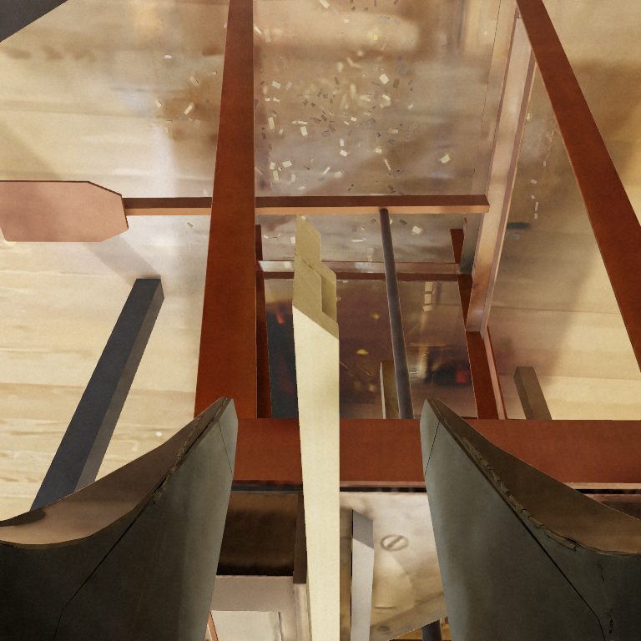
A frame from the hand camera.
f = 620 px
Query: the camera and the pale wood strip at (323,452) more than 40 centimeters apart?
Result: No
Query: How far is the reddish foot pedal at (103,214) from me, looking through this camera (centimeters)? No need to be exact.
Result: 78 centimeters from the camera.
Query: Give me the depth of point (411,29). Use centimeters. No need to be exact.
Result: It's 102 centimeters away.
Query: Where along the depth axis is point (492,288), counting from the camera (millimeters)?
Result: Roughly 865 millimeters from the viewpoint.
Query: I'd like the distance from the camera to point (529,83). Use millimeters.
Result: Approximately 697 millimeters.
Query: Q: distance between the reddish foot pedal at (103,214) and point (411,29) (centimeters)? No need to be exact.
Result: They're about 60 centimeters apart.
